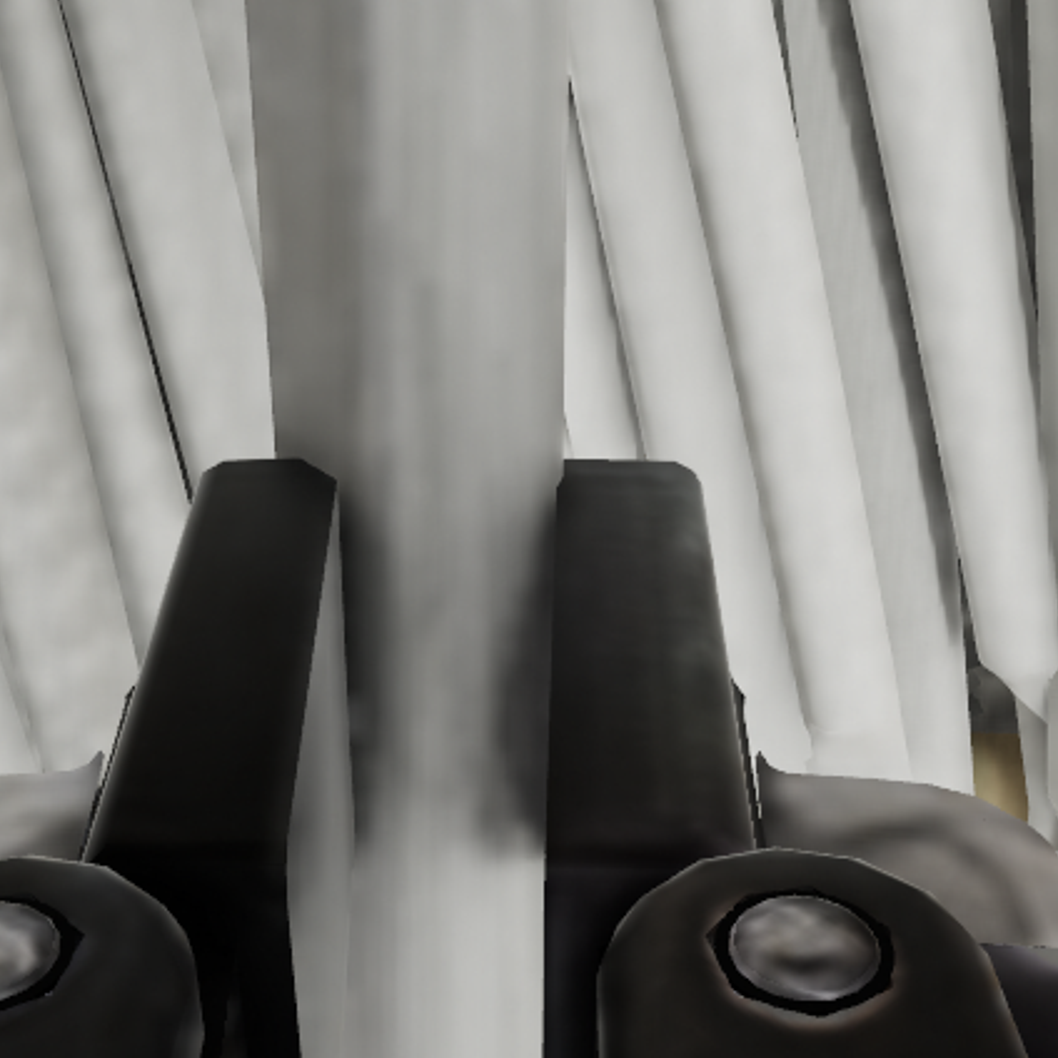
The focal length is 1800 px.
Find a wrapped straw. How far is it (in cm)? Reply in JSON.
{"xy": [971, 220], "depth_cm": 19.6}
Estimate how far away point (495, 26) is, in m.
0.077
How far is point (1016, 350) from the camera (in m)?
0.205
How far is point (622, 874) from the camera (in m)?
0.062
